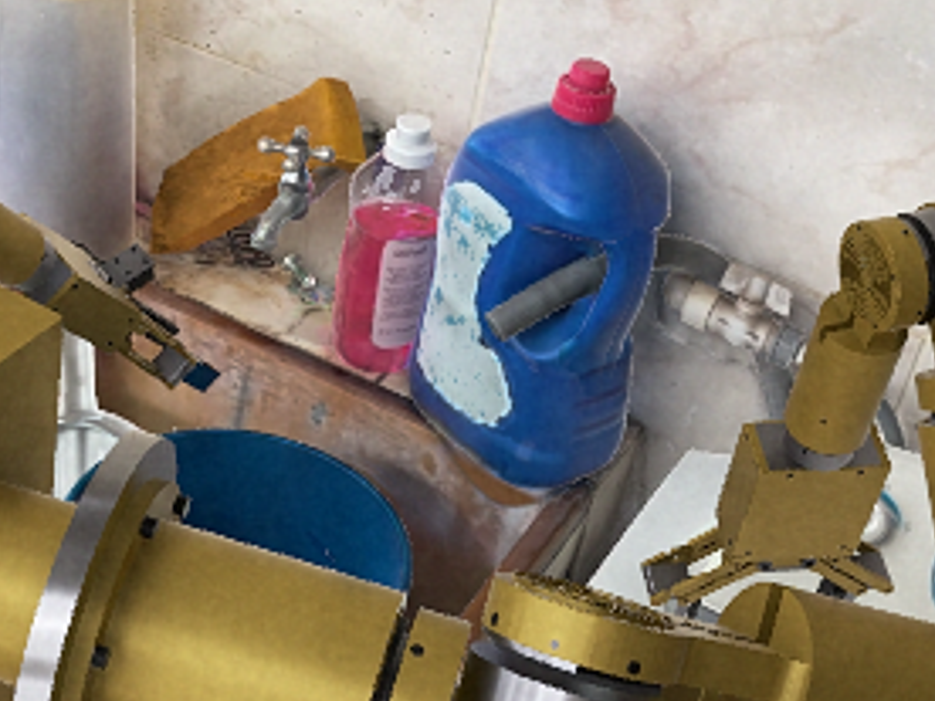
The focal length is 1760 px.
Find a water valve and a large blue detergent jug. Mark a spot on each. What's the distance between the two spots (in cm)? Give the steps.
Water valve: at (784, 336), depth ≈ 140.4 cm
Large blue detergent jug: at (557, 181), depth ≈ 134.9 cm
Difference across the image ≈ 22.4 cm
Depth difference = 140.4 - 134.9 = 5.5 cm
Total distance = sqrt(difference across the image^2 + depth difference^2) = sqrt(22.4^2 + 5.5^2) = 23.1 cm
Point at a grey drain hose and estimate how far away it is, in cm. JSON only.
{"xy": [577, 286], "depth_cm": 140.4}
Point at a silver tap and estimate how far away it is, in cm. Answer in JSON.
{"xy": [265, 238], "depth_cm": 147.2}
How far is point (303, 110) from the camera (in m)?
1.56
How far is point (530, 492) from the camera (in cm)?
151.1
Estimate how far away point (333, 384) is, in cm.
157.8
